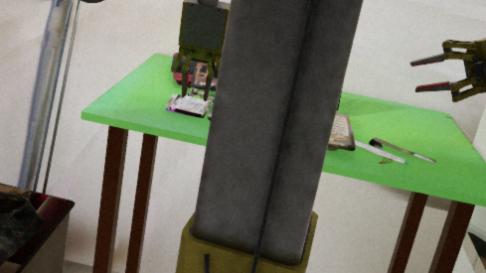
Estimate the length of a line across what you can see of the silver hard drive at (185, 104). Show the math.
Actual size ≈ 8.7 cm
Endpoints: (168, 101), (208, 109)
Size in the image = √((208 - 168)² + (109 - 101)²) = 41 px
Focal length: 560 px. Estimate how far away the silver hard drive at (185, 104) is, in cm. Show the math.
Depth = focal length · actual size / size in the image = 560 · 8.7 / 41 = 118.8 cm
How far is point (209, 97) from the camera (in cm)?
127.2
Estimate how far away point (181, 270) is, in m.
0.623
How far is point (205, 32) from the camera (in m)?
1.107
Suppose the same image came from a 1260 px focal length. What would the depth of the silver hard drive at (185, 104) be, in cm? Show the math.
Depth = focal length · actual size / size in the image = 1260 · 8.7 / 41 = 267.4 cm
